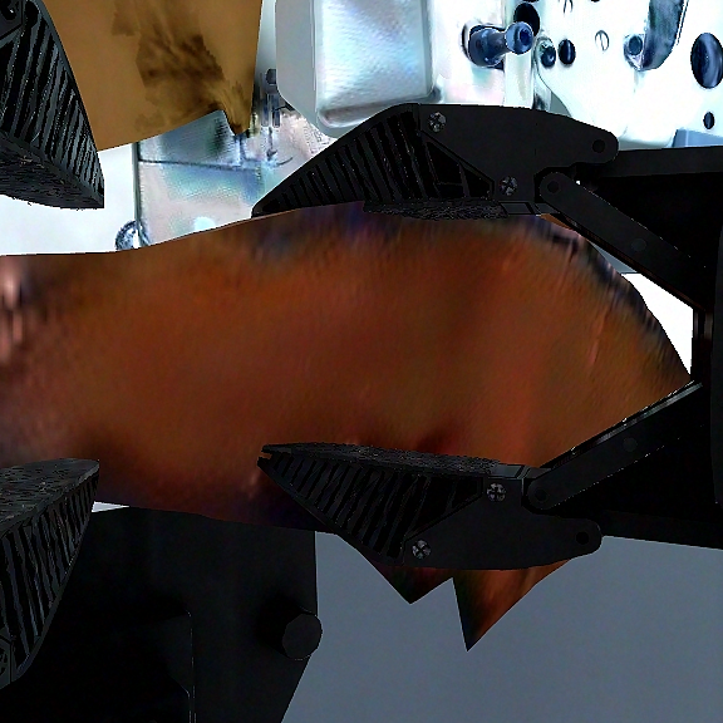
<question>gap between jaw tips and the spot at 480,367 in centimetres?</question>
<answer>~13.4 centimeters</answer>
<question>Is the gap between the fingertips and the spot at 608,68 smaller than 18 centimeters?</question>
<answer>No</answer>
<question>From the tips of the fingers, how far forward along the approach axis is the spot at 355,1 in centimetres?</question>
<answer>~14.9 centimeters</answer>
<question>The spot at 355,1 sideways from the fingers: how far in centimetres?</question>
<answer>3.2 centimeters right</answer>
